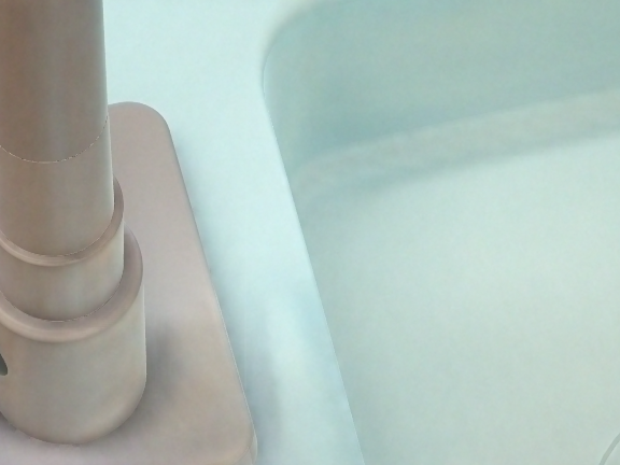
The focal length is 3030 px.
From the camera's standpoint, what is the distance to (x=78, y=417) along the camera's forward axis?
0.53m

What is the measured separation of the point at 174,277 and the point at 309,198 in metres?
0.09

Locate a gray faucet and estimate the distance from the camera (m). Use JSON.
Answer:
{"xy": [72, 264], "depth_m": 0.484}

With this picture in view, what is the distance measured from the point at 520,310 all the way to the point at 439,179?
0.115 feet

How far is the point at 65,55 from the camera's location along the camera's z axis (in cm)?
43.5

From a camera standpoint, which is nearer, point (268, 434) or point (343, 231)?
point (268, 434)

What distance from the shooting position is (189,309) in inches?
21.59

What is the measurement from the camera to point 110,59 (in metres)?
0.58

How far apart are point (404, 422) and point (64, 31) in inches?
7.98

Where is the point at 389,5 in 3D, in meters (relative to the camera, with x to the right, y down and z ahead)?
(0.016, -0.045, 0.603)

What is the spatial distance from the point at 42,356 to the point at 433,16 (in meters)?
0.14

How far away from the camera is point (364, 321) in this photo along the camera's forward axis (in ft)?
2.05

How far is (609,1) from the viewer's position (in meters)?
0.62

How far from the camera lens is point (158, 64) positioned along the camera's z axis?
584mm

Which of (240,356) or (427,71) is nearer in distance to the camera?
(240,356)

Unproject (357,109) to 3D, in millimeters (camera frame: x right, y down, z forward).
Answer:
(10, -26, 629)

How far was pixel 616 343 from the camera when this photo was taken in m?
0.62

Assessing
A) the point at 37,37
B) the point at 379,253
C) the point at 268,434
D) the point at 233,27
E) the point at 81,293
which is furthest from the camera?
the point at 379,253
